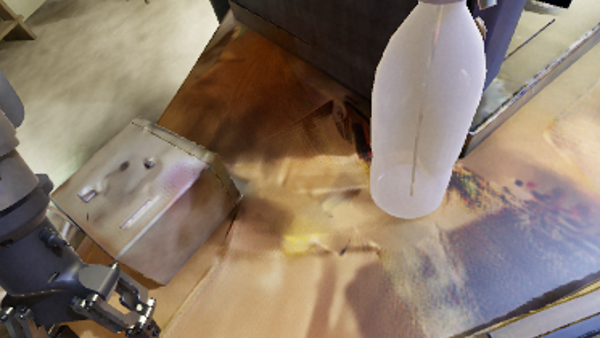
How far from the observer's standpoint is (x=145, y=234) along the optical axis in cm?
30.0

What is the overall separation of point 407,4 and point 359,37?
0.292 ft

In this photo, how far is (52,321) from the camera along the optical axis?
0.24 metres

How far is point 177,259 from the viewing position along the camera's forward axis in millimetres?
359

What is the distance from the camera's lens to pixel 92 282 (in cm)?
23.0

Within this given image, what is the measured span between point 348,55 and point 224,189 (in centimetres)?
23.9

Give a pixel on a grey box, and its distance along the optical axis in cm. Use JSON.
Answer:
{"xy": [135, 219], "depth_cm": 30.7}

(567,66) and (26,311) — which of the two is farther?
(567,66)

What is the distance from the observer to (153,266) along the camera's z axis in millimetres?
330

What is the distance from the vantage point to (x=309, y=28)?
478mm

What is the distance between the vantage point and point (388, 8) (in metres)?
0.34

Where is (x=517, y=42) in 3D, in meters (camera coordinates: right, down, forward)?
(0.291, -0.169, 0.469)

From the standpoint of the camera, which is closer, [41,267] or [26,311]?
[41,267]

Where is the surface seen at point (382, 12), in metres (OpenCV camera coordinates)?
(0.082, -0.160, 0.348)

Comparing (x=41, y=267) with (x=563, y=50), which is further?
(x=563, y=50)

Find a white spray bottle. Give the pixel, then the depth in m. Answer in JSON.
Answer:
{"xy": [420, 136], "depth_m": 0.249}

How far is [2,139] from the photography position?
18.2 centimetres

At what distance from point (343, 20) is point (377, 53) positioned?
0.06 meters

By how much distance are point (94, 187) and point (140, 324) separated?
0.17m
